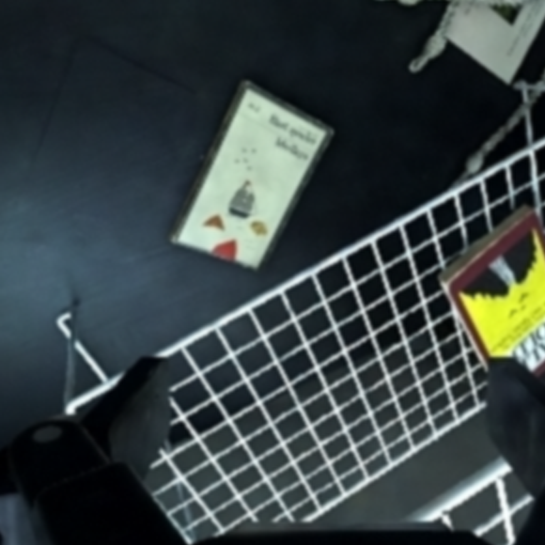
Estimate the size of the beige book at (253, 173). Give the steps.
Actual size: about 17.5 cm
Endpoints: (213, 254), (288, 104)
Size in pixels = sqrt((288 - 213)^2 + (254 - 104)^2) = 168 px
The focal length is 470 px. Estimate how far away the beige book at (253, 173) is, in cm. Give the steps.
Depth = focal length * actual size / size in pixels = 470 * 17.5 / 168 = 49.0 cm
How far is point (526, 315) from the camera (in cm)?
44.5
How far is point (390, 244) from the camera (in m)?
0.62
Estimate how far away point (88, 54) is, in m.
0.41
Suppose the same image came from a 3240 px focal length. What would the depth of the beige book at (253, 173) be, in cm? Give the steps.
Depth = focal length * actual size / size in pixels = 3240 * 17.5 / 168 = 337.5 cm
